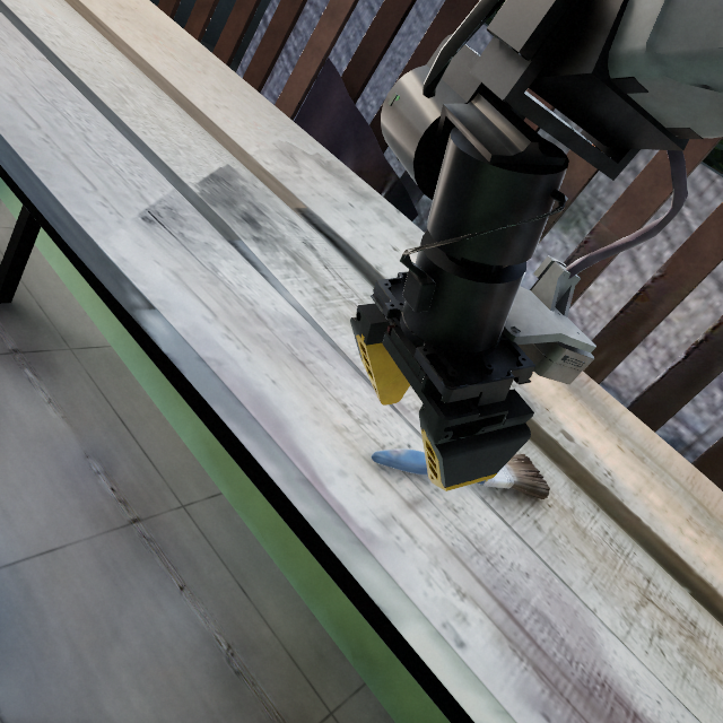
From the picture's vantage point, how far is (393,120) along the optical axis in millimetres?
361

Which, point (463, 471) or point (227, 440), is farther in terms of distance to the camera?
point (227, 440)

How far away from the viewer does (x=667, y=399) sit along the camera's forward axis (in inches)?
32.30

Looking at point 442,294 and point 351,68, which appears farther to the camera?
point 351,68

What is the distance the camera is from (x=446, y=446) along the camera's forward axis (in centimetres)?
34.4

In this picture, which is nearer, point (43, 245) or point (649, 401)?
point (649, 401)

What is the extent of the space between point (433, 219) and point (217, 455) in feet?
3.03

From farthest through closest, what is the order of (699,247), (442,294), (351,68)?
1. (351,68)
2. (699,247)
3. (442,294)

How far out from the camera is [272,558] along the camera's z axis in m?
1.10

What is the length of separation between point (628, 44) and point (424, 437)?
21.2cm

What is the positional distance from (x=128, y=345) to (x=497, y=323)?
1.08 meters

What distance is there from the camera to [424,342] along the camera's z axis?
34.9 centimetres

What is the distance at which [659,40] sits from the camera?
22.6cm

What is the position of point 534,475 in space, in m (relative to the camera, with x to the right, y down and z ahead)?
(0.139, 0.091, 0.519)

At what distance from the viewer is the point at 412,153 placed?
1.113ft

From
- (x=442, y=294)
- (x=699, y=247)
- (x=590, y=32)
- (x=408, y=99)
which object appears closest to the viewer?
(x=590, y=32)

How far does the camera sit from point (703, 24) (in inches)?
8.50

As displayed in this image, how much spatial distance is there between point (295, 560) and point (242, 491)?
6.04 inches

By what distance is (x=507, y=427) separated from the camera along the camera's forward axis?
0.36m

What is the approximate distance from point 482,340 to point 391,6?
839mm

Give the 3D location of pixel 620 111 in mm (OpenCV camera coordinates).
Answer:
(105, -102, 264)

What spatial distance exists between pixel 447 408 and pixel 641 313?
58.6cm

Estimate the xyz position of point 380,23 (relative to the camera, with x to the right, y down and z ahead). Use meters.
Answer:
(0.029, -0.525, 1.008)
